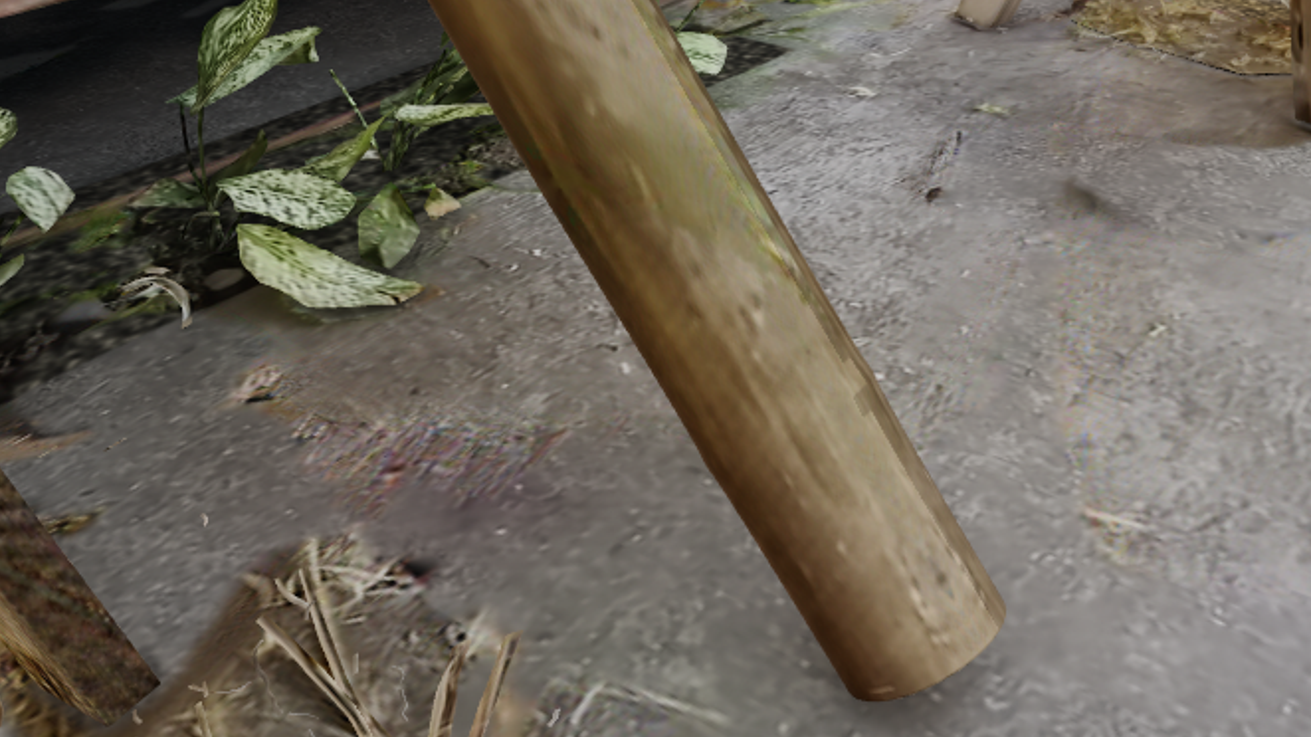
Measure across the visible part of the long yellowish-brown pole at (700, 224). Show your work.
Actual size ≈ 8.3 cm
Opposite edges: (598, 284), (764, 188)
Apparent size = sqrt((764 - 598)^2 + (284 - 188)^2) = 192 px
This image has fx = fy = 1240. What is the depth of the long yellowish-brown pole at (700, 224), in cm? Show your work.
Depth = focal length * actual size / apparent size = 1240 * 8.3 / 192 = 53.6 cm
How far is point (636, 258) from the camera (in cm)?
51.6
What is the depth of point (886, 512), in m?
0.538
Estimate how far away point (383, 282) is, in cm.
91.7
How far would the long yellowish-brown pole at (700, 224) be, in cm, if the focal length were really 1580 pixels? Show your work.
Depth = focal length * actual size / apparent size = 1580 * 8.3 / 192 = 68.3 cm
